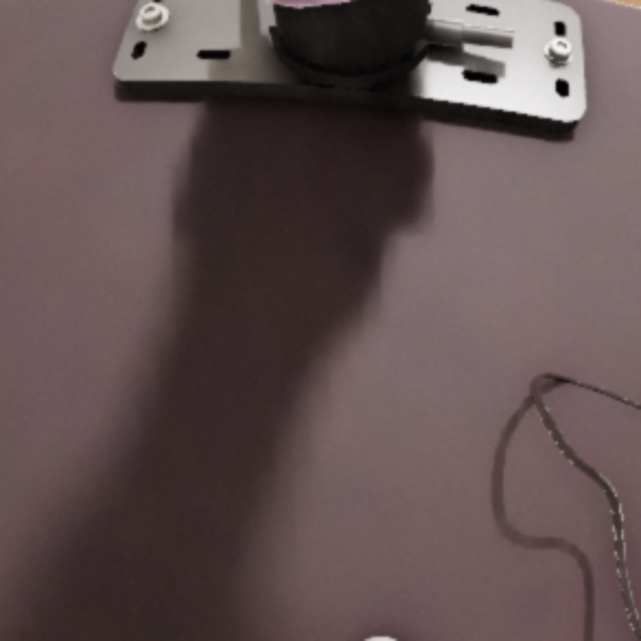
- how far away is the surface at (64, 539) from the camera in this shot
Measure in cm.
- about 21.6 centimeters
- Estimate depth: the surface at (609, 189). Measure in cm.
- about 24.3 centimeters
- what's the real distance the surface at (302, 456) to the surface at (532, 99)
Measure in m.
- about 0.168 meters
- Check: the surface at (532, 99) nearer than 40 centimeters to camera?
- yes
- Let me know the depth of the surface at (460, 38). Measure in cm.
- about 24.0 centimeters
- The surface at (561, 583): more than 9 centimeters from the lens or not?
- yes
